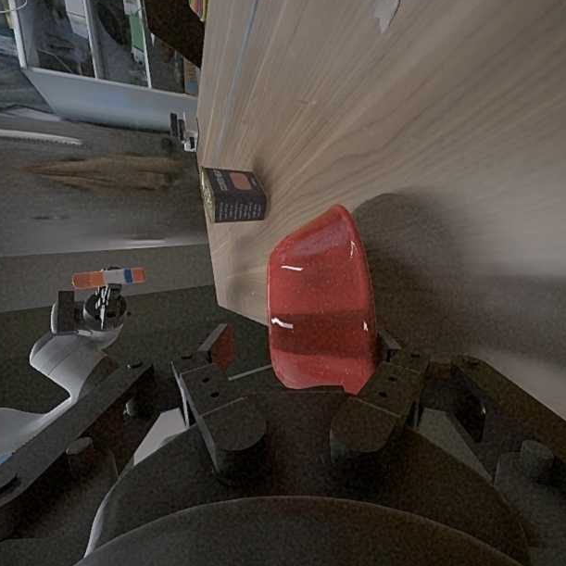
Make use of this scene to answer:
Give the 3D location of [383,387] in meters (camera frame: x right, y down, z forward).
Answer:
(0.029, 0.031, 0.070)

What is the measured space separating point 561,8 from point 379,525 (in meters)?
0.177

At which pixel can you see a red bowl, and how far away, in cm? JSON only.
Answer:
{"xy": [328, 248], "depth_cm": 13.6}

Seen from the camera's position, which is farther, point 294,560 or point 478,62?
point 478,62

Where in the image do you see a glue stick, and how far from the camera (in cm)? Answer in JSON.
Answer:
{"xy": [113, 275], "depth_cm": 43.5}

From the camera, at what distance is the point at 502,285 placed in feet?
0.396

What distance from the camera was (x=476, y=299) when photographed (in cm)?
13.2

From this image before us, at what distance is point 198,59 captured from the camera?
0.806 metres

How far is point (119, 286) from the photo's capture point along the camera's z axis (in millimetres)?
442

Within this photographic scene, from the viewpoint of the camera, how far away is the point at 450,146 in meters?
0.135

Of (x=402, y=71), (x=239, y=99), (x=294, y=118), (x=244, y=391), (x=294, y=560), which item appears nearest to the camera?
(x=294, y=560)

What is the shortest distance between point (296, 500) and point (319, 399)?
55 mm

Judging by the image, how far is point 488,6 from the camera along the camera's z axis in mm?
112

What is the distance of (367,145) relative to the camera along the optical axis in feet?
0.621

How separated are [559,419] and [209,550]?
9.0 cm

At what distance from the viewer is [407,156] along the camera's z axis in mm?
160

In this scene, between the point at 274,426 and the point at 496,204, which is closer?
the point at 274,426

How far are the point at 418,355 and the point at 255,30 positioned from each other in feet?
1.558

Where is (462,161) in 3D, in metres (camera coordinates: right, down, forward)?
(0.098, -0.066, 0.130)
